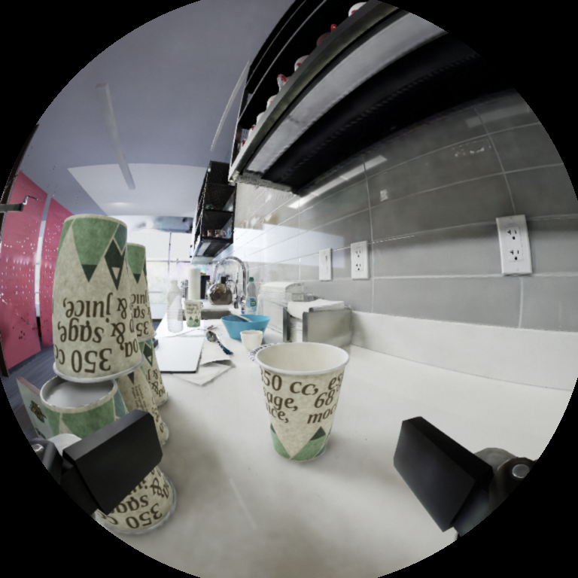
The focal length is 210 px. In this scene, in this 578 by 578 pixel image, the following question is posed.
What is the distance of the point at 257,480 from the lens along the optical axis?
13.3cm

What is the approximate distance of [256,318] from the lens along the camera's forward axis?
790mm

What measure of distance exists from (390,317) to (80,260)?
1.872 feet

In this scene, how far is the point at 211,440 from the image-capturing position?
0.185m

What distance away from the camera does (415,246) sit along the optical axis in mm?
438

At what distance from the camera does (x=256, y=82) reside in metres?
0.666

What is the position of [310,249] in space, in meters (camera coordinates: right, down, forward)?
(0.087, -0.160, 0.831)

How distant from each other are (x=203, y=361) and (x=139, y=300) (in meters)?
0.277

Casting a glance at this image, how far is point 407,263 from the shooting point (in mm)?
460

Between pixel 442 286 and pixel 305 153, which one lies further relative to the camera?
pixel 305 153

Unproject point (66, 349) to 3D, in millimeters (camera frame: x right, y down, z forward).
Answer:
(-148, 40, 77)

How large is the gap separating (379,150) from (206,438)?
0.767 metres

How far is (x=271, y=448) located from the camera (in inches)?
7.20

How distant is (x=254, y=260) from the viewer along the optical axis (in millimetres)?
1419

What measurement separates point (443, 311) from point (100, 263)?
1.807ft

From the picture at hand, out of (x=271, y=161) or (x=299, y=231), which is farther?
(x=299, y=231)

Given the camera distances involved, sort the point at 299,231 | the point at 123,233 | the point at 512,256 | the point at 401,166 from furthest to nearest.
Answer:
the point at 299,231, the point at 401,166, the point at 512,256, the point at 123,233

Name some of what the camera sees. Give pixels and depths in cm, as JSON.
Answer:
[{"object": "plastic bottle", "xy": [174, 311], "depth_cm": 69.8}, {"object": "coffee cup", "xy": [316, 381], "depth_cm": 14.9}]
